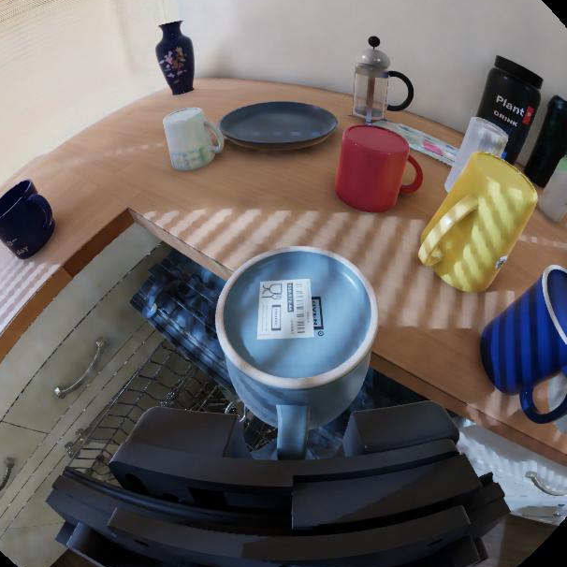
Question: Is the tool tip left of the dark blue mug @ (508, 347)? Return JSON.
Answer: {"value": true}

Question: The yellow mug @ (466, 239): how far above or below the gripper axis, as the wrist camera sees it (meters)? Return JSON. Positive means down.
Answer: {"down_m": -0.111}

Question: Please report the left/right offset of the yellow mug @ (466, 239) from the gripper. Give it in meters. Return JSON. Use signs: + is right.
Answer: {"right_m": 0.164}

Question: Estimate the distance from the camera to the yellow mug @ (466, 239). Give it in meters. Return JSON.
Answer: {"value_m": 0.197}

Question: How far should I advance the hand so its fingertips are level with the dark blue mug @ (508, 347) (meters)? Return JSON.
Answer: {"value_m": 0.036}

Question: Given the wrist camera frame, should the end effector be moved up or down to point directly at the dark blue mug @ (508, 347)? Return JSON.
Answer: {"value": "up"}

